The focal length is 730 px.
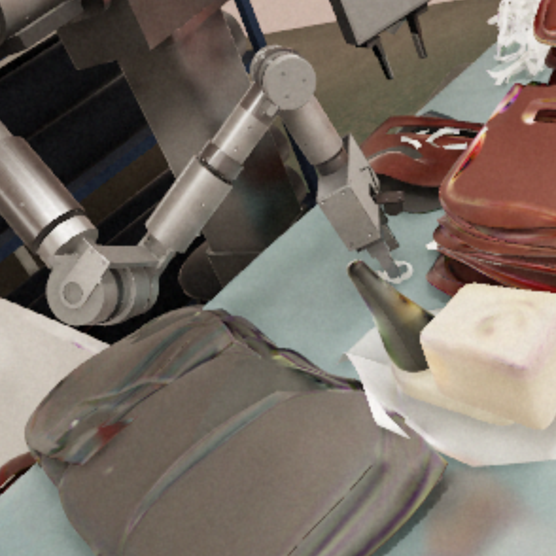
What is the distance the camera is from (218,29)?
1204mm

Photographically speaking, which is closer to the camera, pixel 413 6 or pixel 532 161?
pixel 532 161

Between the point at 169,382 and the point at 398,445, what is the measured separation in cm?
35.4

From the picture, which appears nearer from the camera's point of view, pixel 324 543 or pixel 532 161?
pixel 324 543

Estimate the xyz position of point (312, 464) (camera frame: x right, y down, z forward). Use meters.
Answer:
(0.036, 0.194, 0.755)

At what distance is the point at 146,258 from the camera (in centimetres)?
87.4

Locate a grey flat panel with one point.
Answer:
(174, 473)

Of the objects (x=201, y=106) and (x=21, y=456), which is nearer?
(x=201, y=106)

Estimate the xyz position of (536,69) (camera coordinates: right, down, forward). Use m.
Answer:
(0.452, -0.365, 1.367)

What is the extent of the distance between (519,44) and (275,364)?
0.92 meters

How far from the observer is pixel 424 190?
119.0cm

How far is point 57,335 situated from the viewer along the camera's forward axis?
1395 millimetres

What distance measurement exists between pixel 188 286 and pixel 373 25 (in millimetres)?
883

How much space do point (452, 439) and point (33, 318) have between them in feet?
3.30

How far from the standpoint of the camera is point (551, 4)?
1.06 meters

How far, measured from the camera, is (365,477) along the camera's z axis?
0.74 m

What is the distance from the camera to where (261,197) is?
4.268ft

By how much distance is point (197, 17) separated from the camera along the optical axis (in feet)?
3.76
